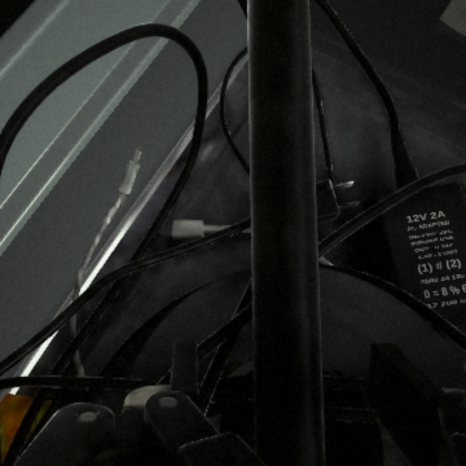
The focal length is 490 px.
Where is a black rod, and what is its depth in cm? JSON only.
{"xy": [273, 193], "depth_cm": 17.8}
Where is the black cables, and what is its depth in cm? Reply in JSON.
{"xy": [429, 220], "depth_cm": 27.0}
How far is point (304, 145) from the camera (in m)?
0.180
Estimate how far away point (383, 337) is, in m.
0.206
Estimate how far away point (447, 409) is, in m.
0.110
